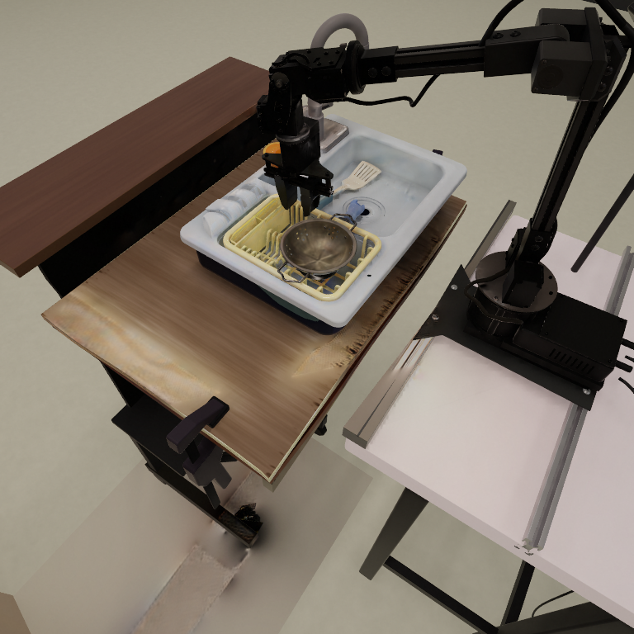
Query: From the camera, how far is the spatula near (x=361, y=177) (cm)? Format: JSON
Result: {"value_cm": 82.2}
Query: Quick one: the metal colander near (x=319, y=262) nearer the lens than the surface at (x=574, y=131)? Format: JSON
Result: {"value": false}
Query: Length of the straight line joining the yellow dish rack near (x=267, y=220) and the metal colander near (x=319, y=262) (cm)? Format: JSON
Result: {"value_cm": 9.7}
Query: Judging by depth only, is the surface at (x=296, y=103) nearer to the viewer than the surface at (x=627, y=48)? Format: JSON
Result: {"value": false}
